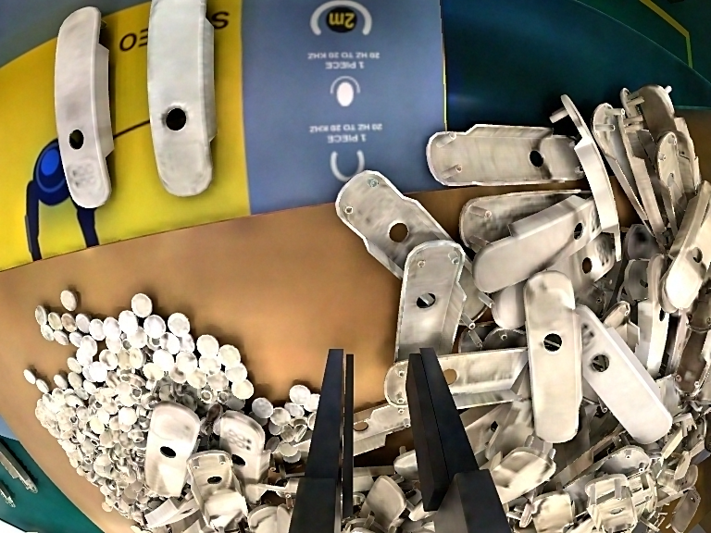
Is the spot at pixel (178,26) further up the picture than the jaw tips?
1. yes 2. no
1
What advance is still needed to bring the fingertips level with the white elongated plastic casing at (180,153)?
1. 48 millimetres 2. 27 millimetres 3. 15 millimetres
1
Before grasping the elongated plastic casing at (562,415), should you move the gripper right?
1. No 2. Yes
2
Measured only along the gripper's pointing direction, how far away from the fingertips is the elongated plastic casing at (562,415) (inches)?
0.6 inches
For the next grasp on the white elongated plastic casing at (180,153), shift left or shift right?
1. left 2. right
1
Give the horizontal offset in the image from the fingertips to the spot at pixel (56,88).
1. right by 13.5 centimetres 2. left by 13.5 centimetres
2
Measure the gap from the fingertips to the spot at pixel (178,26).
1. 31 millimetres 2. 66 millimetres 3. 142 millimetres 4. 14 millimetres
3
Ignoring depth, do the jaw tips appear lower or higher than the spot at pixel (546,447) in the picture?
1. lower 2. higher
2
